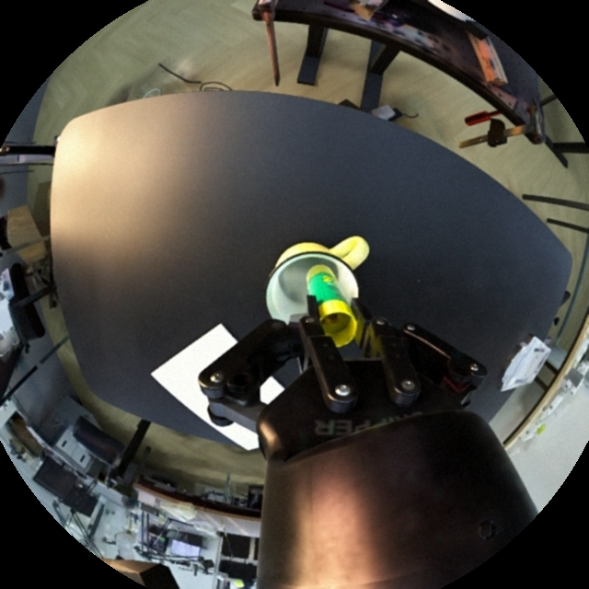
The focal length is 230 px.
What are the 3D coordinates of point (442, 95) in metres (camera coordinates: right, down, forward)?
(0.787, -1.062, 0.680)

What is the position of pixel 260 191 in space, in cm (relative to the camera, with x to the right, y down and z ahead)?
(-4.2, -12.7, 25.9)

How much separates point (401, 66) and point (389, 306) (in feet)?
4.24

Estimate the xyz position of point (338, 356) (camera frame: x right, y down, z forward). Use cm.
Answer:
(1.8, 2.5, 8.9)

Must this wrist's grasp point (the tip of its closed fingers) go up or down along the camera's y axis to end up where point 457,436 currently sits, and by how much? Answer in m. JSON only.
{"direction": "down", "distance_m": 0.018}

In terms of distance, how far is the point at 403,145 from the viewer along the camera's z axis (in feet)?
0.76

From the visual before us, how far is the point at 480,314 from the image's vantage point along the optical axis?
1.078 feet

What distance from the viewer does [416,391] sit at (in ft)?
0.22

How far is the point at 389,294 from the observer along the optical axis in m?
0.31

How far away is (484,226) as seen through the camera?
0.27 m

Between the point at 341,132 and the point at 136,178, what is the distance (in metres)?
0.29

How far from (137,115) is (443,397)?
44.4 centimetres

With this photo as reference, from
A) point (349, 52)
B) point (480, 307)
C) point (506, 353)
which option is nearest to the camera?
point (480, 307)

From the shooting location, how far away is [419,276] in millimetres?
301

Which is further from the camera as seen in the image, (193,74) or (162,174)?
(193,74)

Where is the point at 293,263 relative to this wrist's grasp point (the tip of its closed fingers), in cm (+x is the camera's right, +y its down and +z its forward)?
(-3.1, -5.0, 11.5)

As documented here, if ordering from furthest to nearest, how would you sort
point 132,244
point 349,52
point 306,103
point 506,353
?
point 349,52
point 506,353
point 132,244
point 306,103

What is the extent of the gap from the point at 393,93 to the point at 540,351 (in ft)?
4.01

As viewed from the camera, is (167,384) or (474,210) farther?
(167,384)

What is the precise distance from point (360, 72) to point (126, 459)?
2649 millimetres

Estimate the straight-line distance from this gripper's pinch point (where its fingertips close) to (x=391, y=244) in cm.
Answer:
17.2

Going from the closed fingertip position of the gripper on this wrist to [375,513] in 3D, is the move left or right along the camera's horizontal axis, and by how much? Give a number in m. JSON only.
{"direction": "left", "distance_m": 0.016}

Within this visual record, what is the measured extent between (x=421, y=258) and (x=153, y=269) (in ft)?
1.31

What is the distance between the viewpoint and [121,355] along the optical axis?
14.14 inches

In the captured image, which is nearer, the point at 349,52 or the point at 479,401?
the point at 479,401

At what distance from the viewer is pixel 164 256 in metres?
0.29

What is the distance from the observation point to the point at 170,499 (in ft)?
1.92
